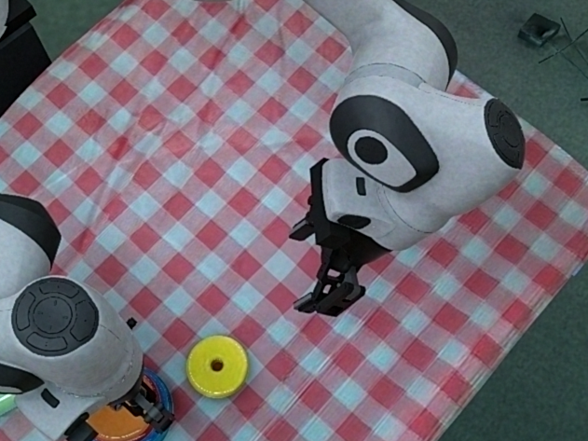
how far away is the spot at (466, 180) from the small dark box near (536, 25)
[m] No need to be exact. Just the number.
1.38
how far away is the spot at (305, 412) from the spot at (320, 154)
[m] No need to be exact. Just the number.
0.34
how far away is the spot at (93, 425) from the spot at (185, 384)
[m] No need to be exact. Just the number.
0.13
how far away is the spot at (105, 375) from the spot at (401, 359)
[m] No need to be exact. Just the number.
0.43
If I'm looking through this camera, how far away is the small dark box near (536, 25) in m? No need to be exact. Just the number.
2.14
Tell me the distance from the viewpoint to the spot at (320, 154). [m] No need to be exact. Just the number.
1.26
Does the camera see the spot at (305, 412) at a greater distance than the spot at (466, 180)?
Yes.
